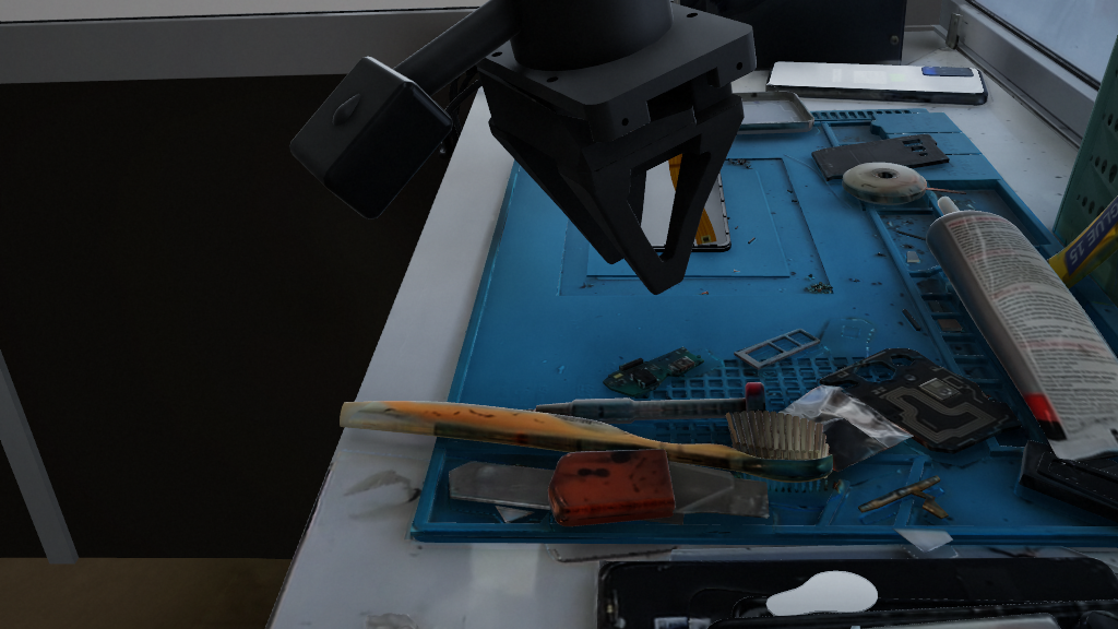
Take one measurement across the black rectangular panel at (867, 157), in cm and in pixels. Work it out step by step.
Actual size ≈ 7.8 cm
Opposite edges: (817, 165), (938, 147)
Size in pixels = √((938 - 817)² + (165 - 147)²) = 122 px
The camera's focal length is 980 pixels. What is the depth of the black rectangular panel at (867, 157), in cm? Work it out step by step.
Depth = focal length × actual size / size in pixels = 980 × 7.8 / 122 = 62.7 cm
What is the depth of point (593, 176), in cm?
32.1
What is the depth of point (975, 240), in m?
0.448
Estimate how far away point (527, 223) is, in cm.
58.1
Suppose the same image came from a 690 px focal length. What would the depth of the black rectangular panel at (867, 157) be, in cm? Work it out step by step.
Depth = focal length × actual size / size in pixels = 690 × 7.8 / 122 = 44.1 cm
